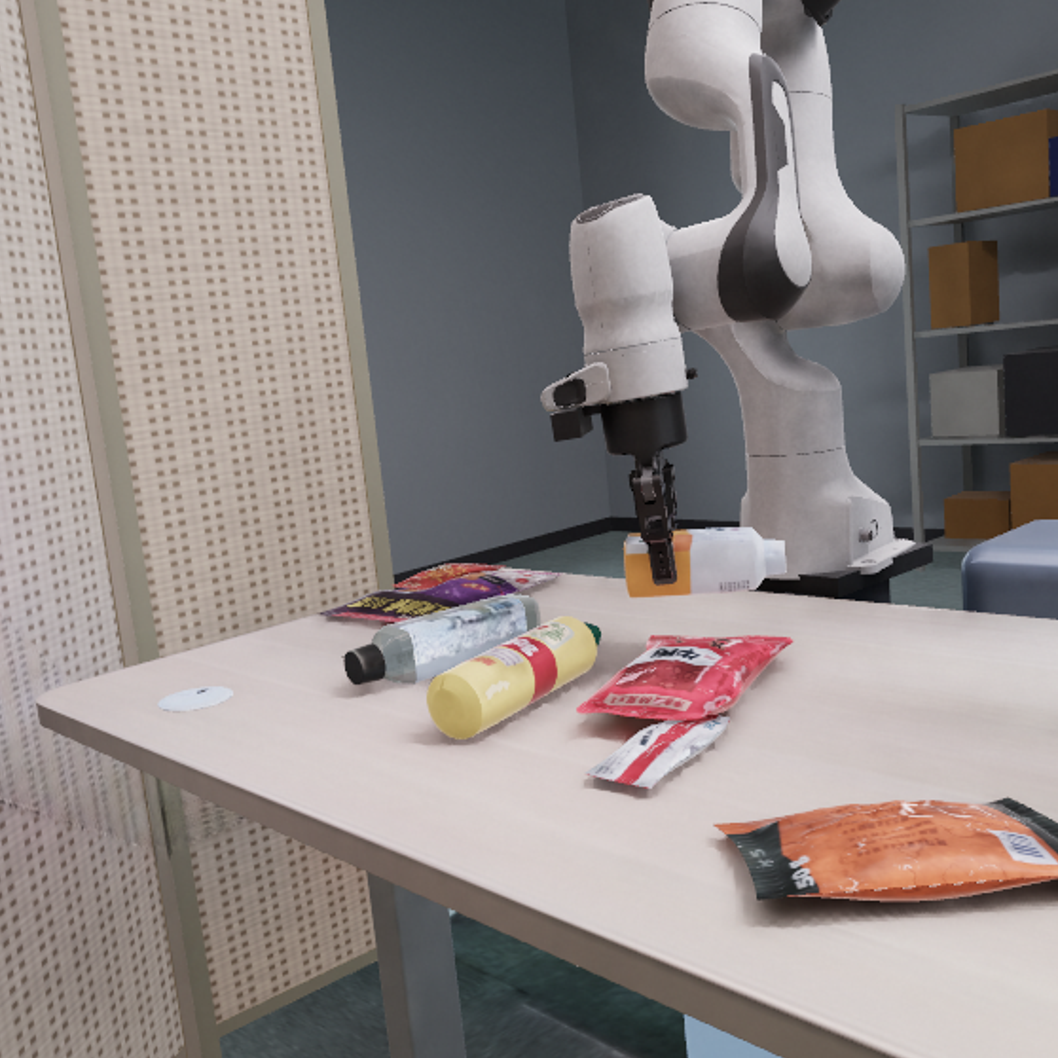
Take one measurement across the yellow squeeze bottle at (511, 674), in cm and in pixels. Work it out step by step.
True size ≈ 5.6 cm
Edges: (497, 646), (527, 706)
Size in the image = √((527 − 497)² + (706 − 646)²) = 67 px
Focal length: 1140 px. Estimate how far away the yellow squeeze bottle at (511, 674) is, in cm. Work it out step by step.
Depth = focal length × true size ÷ size in the image = 1140 × 5.6 ÷ 67 = 95.3 cm
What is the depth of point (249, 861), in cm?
176.1
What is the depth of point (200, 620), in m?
1.685
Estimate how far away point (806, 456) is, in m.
1.277
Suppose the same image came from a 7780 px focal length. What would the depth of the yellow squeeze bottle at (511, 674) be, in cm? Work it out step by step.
Depth = focal length × true size ÷ size in the image = 7780 × 5.6 ÷ 67 = 650.3 cm
